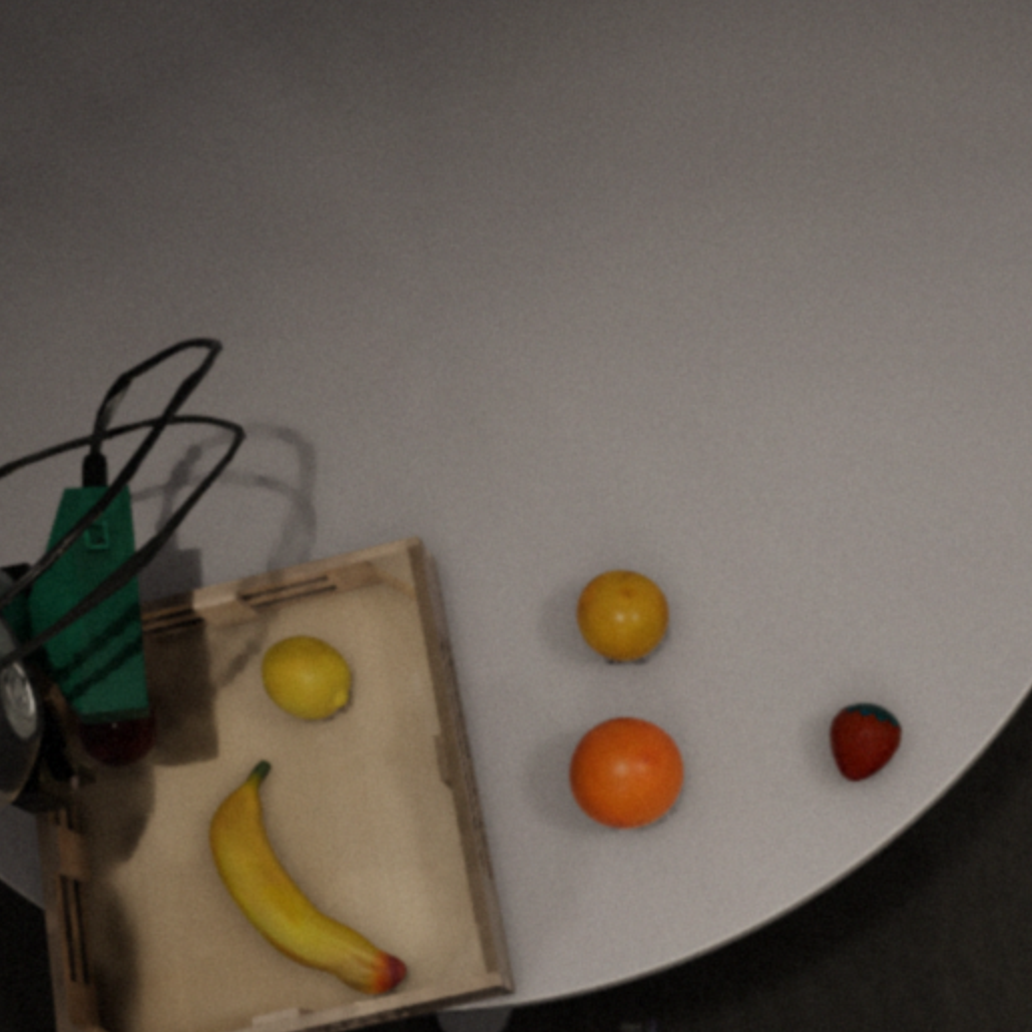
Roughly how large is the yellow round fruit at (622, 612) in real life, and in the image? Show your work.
Real span ~ 6.0 cm
Edges: (622, 569), (622, 661)
Apparent span = 661 - 569 = 92 px
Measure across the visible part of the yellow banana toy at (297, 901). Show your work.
Real span ~ 15.6 cm
Edges: (227, 797), (358, 991)
Apparent span = sqrt((358 - 227)**2 + (991 - 797)**2) = 234 px
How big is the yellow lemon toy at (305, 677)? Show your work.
Real span ~ 5.7 cm
Edges: (263, 677), (350, 677)
Apparent span = 350 - 263 = 87 px
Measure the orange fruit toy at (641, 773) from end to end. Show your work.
Real span ~ 7.2 cm
Edges: (569, 773), (683, 773)
Apparent span = 683 - 569 = 114 px
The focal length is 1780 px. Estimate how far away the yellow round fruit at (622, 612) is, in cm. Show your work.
Depth = focal length * real span / apparent span = 1780 * 6.0 / 92 = 116.1 cm
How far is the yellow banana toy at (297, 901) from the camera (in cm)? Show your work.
Depth = focal length * real span / apparent span = 1780 * 15.6 / 234 = 118.7 cm
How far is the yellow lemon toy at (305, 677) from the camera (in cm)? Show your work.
Depth = focal length * real span / apparent span = 1780 * 5.7 / 87 = 116.6 cm
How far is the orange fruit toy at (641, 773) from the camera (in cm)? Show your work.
Depth = focal length * real span / apparent span = 1780 * 7.2 / 114 = 112.4 cm
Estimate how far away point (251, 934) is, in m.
1.16
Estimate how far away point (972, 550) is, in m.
1.18
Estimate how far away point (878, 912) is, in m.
1.85
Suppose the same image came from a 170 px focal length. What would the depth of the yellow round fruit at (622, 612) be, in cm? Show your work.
Depth = focal length * real span / apparent span = 170 * 6.0 / 92 = 11.1 cm
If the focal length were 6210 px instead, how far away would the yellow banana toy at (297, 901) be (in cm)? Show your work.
Depth = focal length * real span / apparent span = 6210 * 15.6 / 234 = 414.0 cm
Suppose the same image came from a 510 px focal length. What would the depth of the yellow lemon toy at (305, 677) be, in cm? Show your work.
Depth = focal length * real span / apparent span = 510 * 5.7 / 87 = 33.4 cm
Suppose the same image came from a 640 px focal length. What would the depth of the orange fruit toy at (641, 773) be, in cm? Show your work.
Depth = focal length * real span / apparent span = 640 * 7.2 / 114 = 40.4 cm
